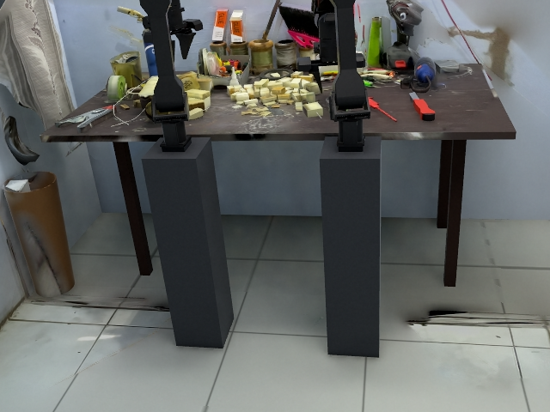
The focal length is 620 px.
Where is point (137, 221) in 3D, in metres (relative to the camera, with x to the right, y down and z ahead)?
(-0.455, 0.052, 2.037)

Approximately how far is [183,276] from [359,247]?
48.5cm

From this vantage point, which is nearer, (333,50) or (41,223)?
(333,50)

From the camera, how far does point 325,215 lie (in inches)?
59.27

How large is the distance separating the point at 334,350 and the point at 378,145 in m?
0.59

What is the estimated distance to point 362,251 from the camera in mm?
1536

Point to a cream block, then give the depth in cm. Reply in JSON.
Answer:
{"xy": [315, 108], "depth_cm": 168.8}

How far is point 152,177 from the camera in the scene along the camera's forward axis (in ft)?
5.04

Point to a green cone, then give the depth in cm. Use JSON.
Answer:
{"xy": [375, 36], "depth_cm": 201.5}

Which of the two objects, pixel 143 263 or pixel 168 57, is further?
pixel 143 263

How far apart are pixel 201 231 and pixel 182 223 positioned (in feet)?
0.17

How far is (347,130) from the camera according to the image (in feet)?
4.71

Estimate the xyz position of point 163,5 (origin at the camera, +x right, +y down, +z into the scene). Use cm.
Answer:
(-25.5, -46.0, 141.6)

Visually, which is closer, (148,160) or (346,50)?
(346,50)

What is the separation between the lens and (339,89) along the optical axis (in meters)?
1.42

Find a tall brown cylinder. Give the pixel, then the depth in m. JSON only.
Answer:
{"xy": [38, 224], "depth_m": 1.921}

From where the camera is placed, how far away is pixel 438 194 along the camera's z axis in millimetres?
2223

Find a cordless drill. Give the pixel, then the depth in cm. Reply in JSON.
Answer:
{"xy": [405, 55], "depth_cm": 198.0}

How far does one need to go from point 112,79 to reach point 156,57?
511 mm

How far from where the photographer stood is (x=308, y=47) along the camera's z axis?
2.06 meters

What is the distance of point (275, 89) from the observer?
1846 mm
